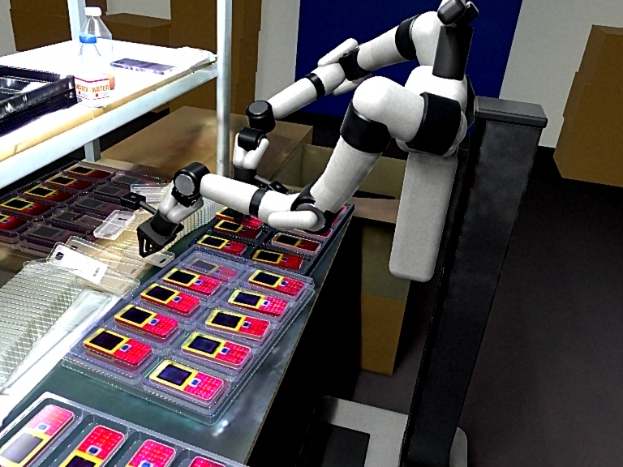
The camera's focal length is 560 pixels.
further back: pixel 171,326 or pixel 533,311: Pixel 533,311.
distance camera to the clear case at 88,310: 117.9 cm.
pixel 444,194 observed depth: 107.6 cm.
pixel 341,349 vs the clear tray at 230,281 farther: Pixel 341,349.
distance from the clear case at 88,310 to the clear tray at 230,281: 30.4 cm.
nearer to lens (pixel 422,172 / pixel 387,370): Pixel 422,172.
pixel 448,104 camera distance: 91.3 cm.
